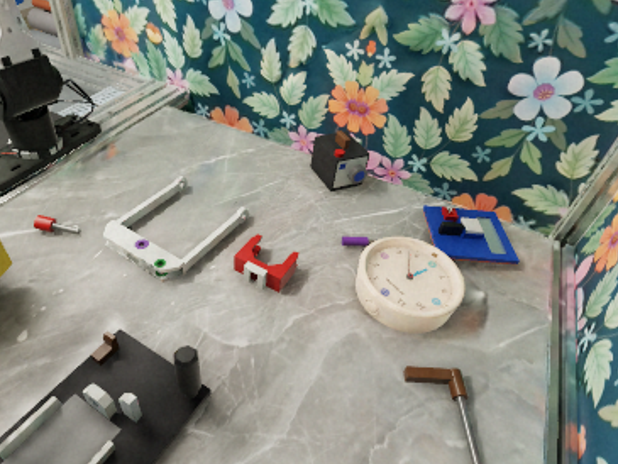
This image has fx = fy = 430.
The z-distance from the camera to the red bracket at <242, 258> is 52 centimeters.
Depth comparison of the round clock at <386, 271> and the brown crank at <459, 395>: the farther is the round clock.
From the viewpoint of this photo, the spot at <540, 153> is 67 centimeters away.
The z-distance from the camera to the spot at <185, 439> is 38 centimeters.
The spot at <110, 268> appears at a camera distance of 51 centimeters.
The camera depth at the spot at <574, 268> is 65 centimeters.
